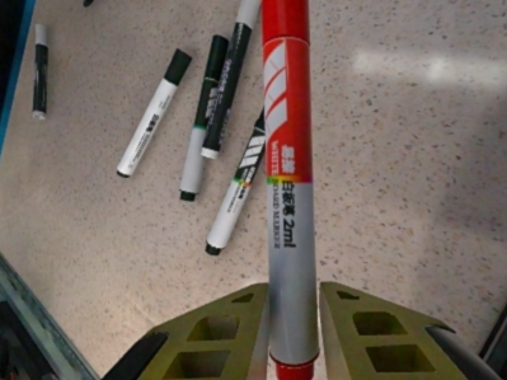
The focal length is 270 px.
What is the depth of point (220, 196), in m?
0.238
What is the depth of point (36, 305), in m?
0.423
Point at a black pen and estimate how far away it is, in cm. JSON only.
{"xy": [216, 125], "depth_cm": 22.7}
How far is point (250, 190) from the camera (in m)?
0.223
